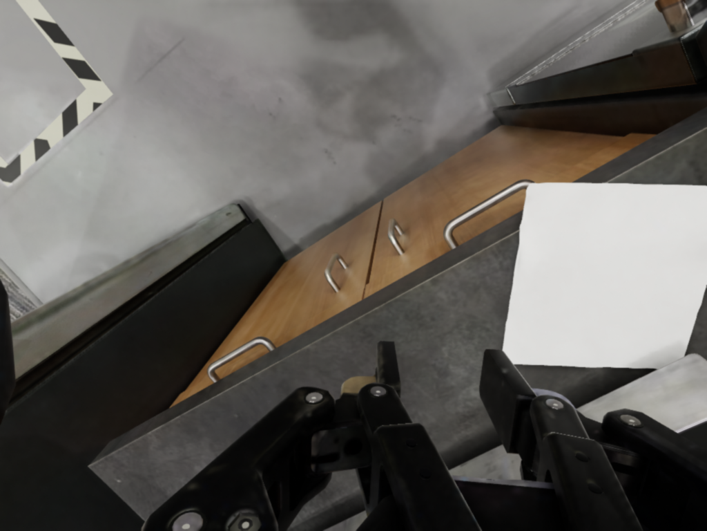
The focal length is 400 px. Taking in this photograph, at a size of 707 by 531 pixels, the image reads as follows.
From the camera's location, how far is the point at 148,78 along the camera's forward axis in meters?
1.13

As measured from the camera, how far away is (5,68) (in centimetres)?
115.8

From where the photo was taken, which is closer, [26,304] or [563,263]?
[563,263]

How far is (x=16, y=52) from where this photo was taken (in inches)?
44.85

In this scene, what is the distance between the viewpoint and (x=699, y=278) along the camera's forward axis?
313 mm

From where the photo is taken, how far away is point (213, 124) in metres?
1.15

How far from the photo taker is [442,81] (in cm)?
105.1

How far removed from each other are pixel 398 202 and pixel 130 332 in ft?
1.91

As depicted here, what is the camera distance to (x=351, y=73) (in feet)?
3.50

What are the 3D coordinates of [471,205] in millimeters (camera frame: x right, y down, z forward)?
(165, -83, 562)

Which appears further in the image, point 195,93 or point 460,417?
point 195,93

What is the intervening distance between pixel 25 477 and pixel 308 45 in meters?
1.04

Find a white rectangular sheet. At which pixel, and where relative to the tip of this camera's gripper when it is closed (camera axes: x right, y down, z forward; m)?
(588, 267), offset (0.153, -0.040, 0.155)

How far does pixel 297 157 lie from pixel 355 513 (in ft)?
3.07

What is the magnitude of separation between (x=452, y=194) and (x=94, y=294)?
1.904 feet

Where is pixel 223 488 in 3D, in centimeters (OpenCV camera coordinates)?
(-2.6, 4.4, 8.0)

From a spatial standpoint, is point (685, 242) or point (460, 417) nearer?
point (685, 242)

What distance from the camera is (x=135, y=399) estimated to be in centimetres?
56.8
